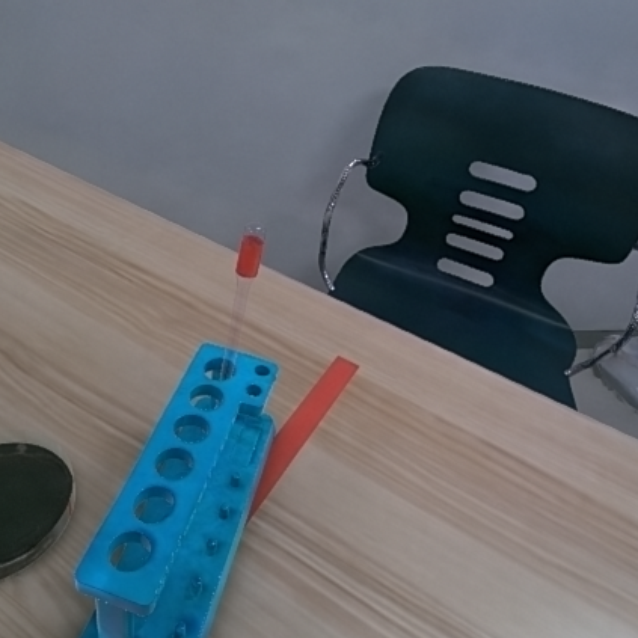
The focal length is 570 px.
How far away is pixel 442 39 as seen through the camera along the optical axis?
3.357 ft

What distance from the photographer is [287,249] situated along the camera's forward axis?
128.5 centimetres

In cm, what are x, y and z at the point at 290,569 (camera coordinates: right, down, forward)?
(-1.7, 13.9, 33.6)

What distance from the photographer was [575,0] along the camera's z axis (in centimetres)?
102.3

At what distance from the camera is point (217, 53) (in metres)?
0.958

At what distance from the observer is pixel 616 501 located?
0.411 meters

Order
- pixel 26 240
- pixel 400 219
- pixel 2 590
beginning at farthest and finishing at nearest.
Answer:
pixel 400 219
pixel 26 240
pixel 2 590

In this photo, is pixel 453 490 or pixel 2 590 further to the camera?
pixel 453 490

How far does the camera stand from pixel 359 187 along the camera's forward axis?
1.210 meters

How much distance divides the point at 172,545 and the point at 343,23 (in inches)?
37.54

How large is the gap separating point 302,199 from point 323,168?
0.085 metres

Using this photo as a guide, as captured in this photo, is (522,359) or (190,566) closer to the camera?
(190,566)

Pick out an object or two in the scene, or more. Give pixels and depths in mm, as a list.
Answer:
- blue test tube rack [186,513]: 268 mm
- clear tube [251,234]: 282 mm

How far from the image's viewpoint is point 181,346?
0.447m

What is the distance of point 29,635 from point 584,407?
152.3cm

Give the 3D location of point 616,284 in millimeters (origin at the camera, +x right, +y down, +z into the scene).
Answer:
(815, -102, 1590)

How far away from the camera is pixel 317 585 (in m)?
0.332

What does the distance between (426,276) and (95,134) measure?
2.252 feet
